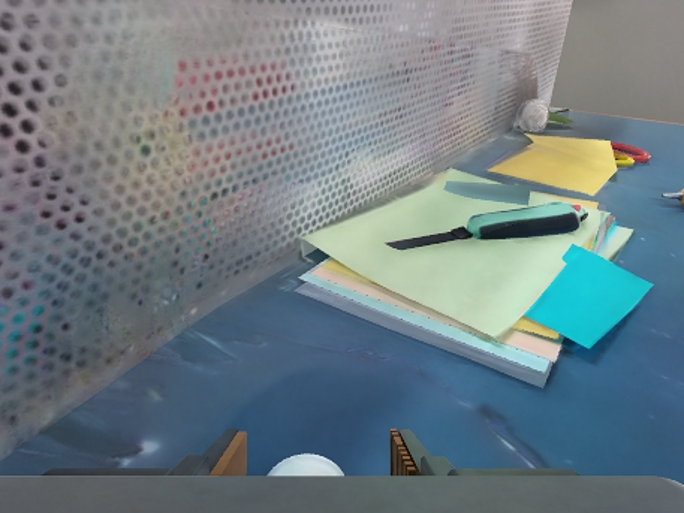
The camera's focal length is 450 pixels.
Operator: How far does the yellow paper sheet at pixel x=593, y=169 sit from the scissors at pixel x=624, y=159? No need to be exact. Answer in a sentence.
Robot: A straight line from the scissors at pixel x=624, y=159 to the yellow paper sheet at pixel x=593, y=169 would be 10 cm long.
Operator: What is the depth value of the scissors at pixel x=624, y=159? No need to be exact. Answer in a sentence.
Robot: From the look of it, the scissors at pixel x=624, y=159 are 72 cm from the camera.
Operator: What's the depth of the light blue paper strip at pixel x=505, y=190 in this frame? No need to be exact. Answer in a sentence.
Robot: In this image, the depth of the light blue paper strip at pixel x=505, y=190 is roughly 58 cm.
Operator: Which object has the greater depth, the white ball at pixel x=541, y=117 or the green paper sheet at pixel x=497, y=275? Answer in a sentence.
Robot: Measured from the camera, the farther of the white ball at pixel x=541, y=117 and the green paper sheet at pixel x=497, y=275 is the white ball.
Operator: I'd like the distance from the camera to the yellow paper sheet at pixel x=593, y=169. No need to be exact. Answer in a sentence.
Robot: The camera depth at the yellow paper sheet at pixel x=593, y=169 is 67 cm.
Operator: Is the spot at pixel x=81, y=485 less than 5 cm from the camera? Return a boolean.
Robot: False
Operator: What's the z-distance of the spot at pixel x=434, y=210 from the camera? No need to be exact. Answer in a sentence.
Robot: The camera depth at the spot at pixel x=434, y=210 is 54 cm.
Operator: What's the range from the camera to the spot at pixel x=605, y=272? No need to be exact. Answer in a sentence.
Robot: Relative to the camera, the spot at pixel x=605, y=272 sits at a depth of 43 cm.
